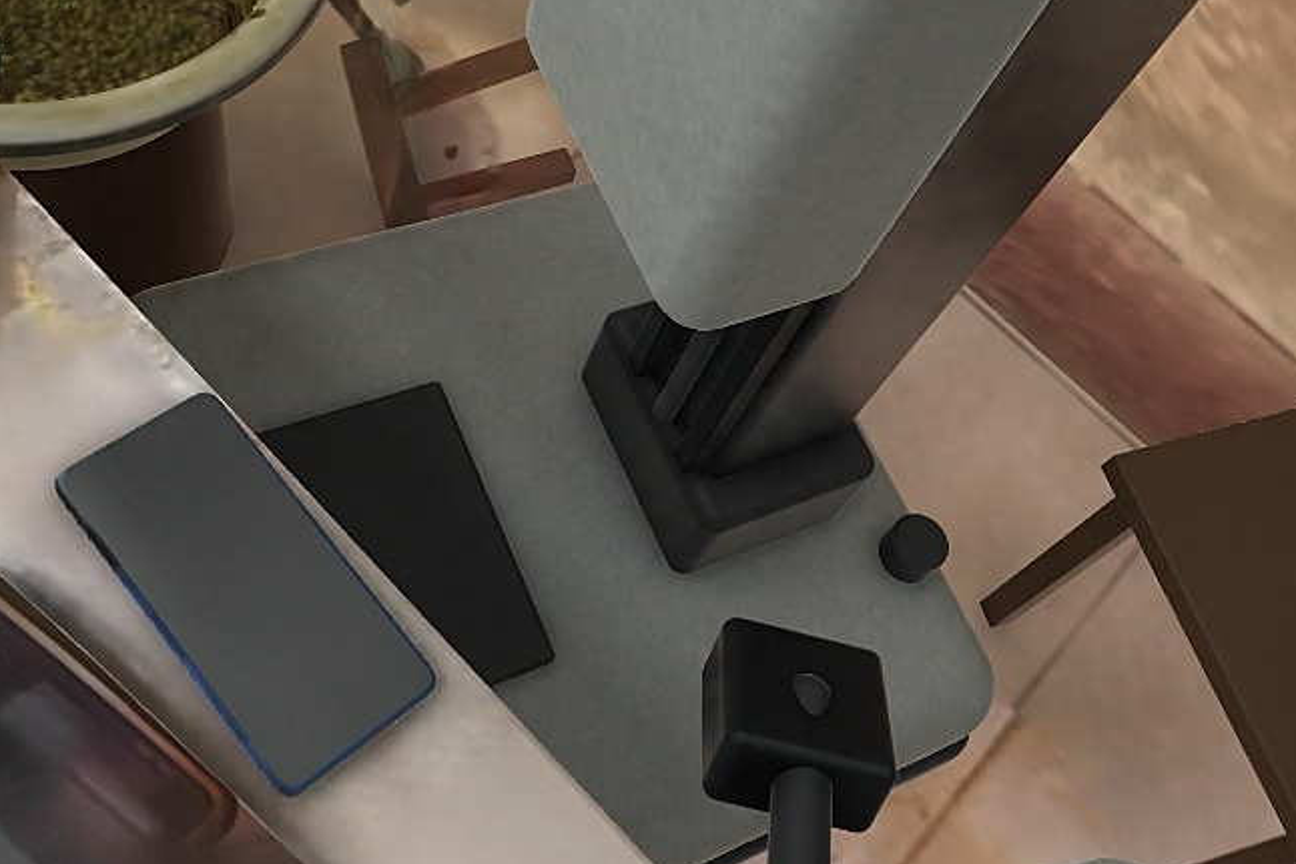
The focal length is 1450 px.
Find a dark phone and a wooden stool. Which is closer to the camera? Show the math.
Dark phone: pixel (217, 500), depth: about 61.3 cm
Wooden stool: pixel (1244, 524), depth: about 98.9 cm
Compare the depths: 61.3 < 98.9
Answer: dark phone
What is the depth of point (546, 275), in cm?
101.7
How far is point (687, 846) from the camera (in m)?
0.856
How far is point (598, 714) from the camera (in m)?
0.869
